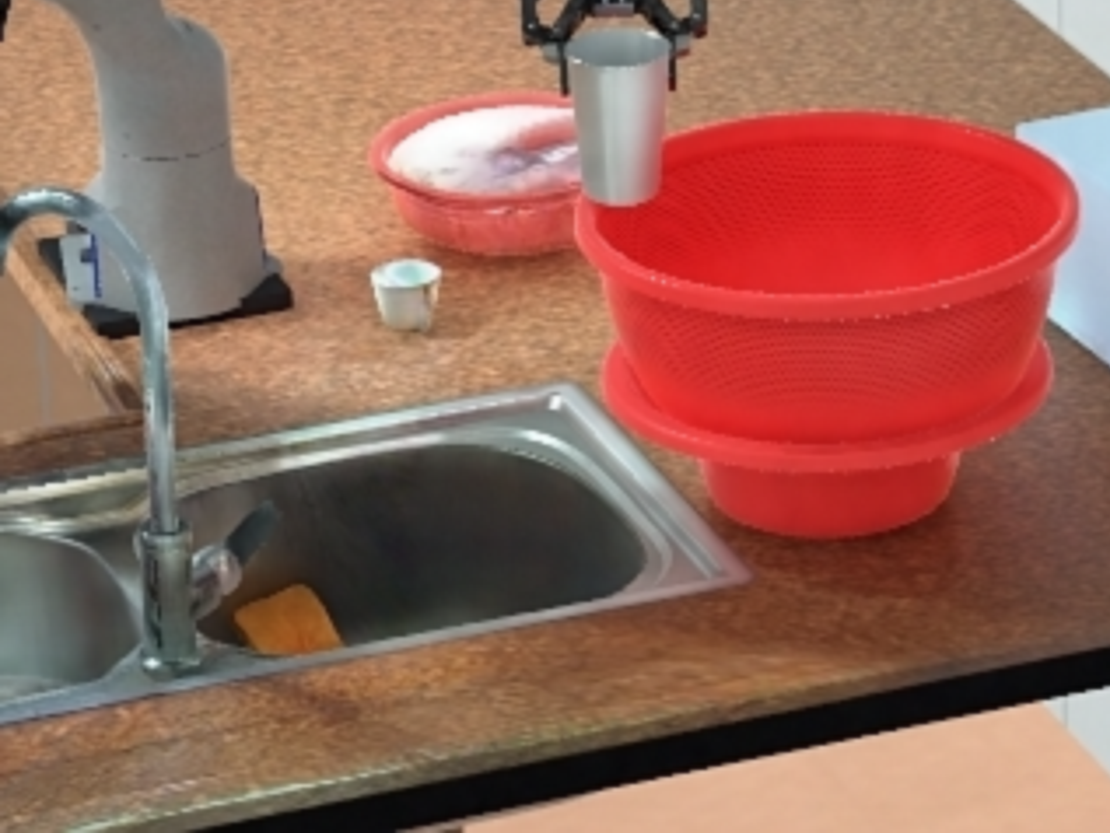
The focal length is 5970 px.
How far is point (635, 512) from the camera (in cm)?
470.8
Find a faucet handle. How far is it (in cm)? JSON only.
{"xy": [229, 558], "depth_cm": 449.0}
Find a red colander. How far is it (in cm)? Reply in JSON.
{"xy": [814, 211], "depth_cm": 480.5}
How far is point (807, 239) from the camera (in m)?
4.807
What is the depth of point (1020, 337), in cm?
456.3
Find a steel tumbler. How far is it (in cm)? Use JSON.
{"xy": [607, 89], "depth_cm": 447.7}
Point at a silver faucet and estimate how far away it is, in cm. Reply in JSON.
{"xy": [176, 600], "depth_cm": 443.0}
